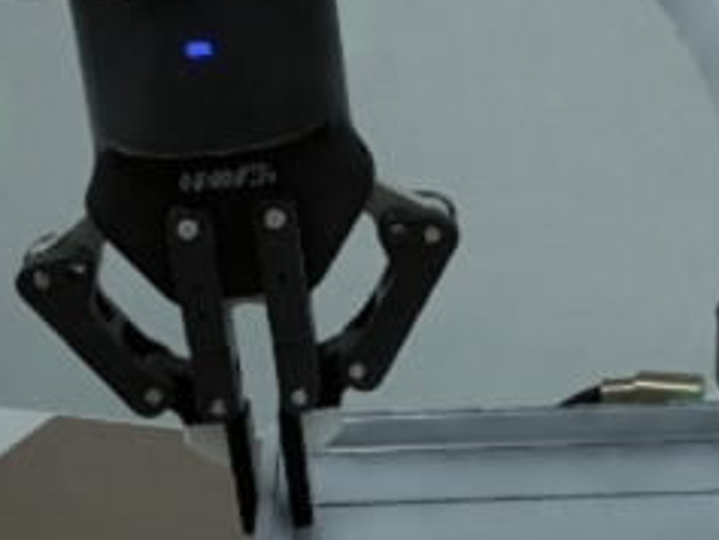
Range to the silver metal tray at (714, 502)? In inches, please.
I'd estimate 29.2in.
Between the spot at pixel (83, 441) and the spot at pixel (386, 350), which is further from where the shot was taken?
Farther: the spot at pixel (83, 441)
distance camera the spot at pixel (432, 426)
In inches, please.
Roughly 31.3in.
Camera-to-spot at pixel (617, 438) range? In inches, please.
About 31.3in.
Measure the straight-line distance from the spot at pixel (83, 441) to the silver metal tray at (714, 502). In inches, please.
My estimate is 15.1in.
